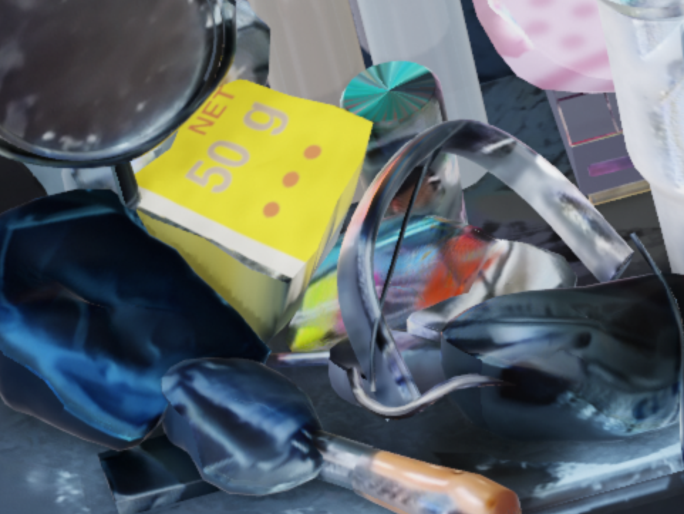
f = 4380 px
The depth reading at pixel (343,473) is 2.56 m.
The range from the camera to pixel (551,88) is 2.72 m.
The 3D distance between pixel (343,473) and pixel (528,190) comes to 0.21 m.
